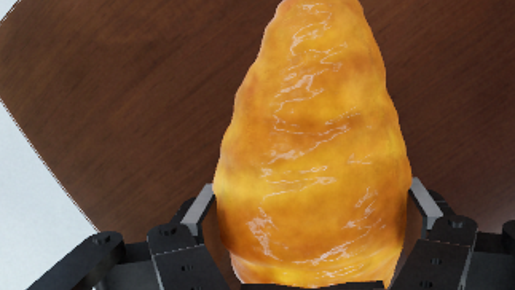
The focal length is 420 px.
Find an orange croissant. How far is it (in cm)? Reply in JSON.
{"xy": [302, 223], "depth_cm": 12.1}
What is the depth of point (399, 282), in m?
0.074
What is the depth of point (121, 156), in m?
0.267
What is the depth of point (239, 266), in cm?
14.3
